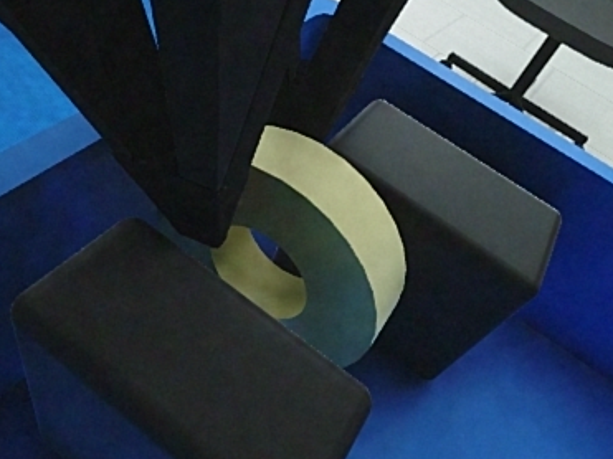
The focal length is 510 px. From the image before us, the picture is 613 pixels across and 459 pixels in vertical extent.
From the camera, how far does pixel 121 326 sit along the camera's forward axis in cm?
8.5

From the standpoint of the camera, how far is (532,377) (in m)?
0.194

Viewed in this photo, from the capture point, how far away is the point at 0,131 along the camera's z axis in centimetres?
29.0

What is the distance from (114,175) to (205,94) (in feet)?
0.217

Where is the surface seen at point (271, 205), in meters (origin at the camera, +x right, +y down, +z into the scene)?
(-0.008, -0.006, 0.122)

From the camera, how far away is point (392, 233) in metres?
0.128

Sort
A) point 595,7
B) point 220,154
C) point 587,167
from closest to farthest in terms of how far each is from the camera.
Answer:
point 220,154 < point 587,167 < point 595,7

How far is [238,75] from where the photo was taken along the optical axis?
6.7cm

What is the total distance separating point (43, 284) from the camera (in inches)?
3.37

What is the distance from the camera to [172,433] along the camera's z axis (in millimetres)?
78

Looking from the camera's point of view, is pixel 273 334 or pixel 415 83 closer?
pixel 273 334

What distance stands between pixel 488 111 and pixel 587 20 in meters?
1.639

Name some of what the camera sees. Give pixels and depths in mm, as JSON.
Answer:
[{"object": "black rectangular block", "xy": [137, 365], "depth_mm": 82}]

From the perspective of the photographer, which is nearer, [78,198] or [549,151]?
[78,198]

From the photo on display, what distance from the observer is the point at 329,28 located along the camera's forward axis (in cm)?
12.1

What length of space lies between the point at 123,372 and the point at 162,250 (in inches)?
0.96

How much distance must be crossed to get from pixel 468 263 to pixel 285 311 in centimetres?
5.3

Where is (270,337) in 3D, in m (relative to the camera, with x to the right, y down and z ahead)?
(-0.007, 0.019, 0.092)
